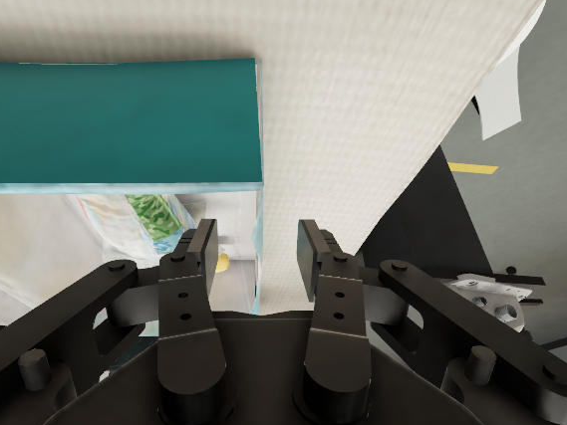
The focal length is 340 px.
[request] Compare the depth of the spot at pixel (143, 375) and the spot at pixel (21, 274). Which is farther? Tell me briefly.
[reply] It's the spot at pixel (21, 274).
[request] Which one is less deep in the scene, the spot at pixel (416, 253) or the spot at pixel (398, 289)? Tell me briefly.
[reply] The spot at pixel (398, 289) sits closer.
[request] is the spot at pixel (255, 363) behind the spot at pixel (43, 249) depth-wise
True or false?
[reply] false
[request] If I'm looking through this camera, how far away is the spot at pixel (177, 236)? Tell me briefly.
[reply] It's about 28.5 centimetres away.
